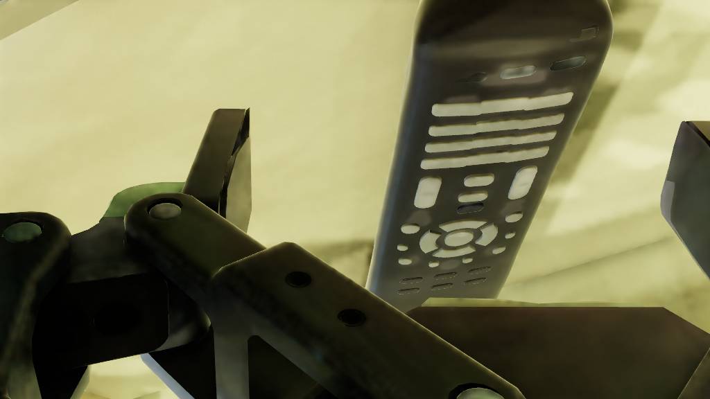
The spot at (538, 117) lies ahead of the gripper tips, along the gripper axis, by 35 mm.
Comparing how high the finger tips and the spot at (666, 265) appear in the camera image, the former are higher.
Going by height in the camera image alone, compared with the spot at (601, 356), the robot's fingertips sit higher.
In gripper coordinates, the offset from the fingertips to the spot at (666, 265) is 124 mm to the right, 133 mm down and 133 mm forward.
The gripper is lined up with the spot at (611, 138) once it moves 73 mm to the right and 50 mm down.
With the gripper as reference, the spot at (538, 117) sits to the right.
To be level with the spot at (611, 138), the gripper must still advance 96 mm.
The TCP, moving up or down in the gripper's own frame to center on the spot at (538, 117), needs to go 14 mm down.
